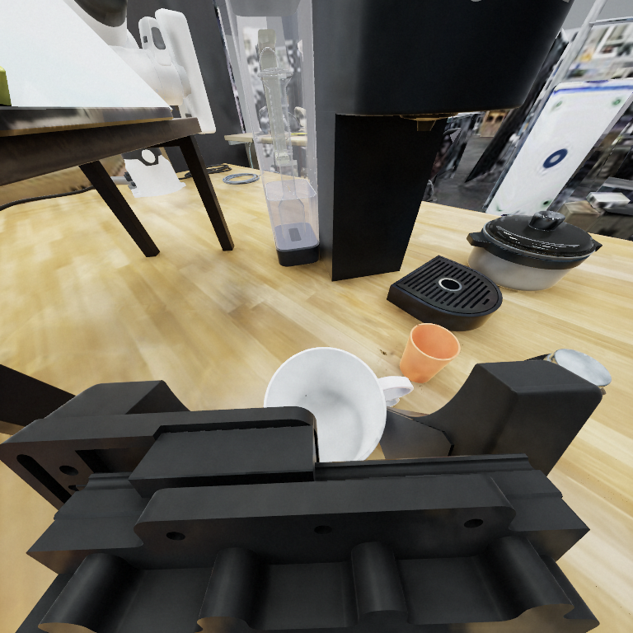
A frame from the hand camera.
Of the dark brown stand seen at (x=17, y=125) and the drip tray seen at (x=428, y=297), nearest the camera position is the dark brown stand.
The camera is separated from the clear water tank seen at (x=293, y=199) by 28cm.
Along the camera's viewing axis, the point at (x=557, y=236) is 25cm out.
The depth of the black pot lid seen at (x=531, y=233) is 26cm.
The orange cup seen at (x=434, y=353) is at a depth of 20cm.
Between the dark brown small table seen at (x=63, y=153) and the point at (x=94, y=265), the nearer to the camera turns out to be the dark brown small table seen at (x=63, y=153).
